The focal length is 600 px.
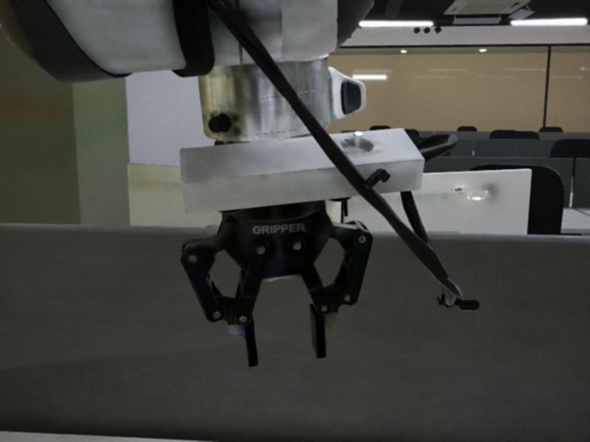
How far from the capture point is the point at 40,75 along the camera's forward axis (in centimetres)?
190.2

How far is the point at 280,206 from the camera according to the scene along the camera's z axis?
390 millimetres

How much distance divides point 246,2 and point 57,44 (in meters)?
0.09

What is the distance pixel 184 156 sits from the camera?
1.078 feet

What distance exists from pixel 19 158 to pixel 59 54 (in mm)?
1876

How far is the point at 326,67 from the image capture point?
384mm

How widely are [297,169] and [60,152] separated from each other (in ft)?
5.92

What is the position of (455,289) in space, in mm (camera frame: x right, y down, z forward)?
(91, 39, 337)

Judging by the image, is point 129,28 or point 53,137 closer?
point 129,28

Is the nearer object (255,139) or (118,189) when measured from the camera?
(255,139)

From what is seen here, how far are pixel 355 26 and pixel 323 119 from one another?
10.0 cm

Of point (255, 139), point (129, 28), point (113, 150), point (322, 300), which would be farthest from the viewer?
point (113, 150)

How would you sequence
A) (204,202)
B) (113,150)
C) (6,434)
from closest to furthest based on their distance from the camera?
(204,202) → (6,434) → (113,150)

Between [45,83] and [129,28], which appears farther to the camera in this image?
[45,83]

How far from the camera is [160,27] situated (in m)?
0.26

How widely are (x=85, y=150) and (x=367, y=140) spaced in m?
1.83

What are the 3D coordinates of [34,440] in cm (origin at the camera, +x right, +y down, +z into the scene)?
(-49.5, 41.6, 112.8)

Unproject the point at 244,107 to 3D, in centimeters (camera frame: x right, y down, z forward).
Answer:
(-3.1, -7.0, 36.3)

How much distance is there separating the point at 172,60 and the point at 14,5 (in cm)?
7.0

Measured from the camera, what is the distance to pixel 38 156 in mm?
1950

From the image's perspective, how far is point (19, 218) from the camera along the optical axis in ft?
6.54

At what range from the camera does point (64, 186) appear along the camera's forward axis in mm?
1961

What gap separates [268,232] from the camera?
16.61 inches
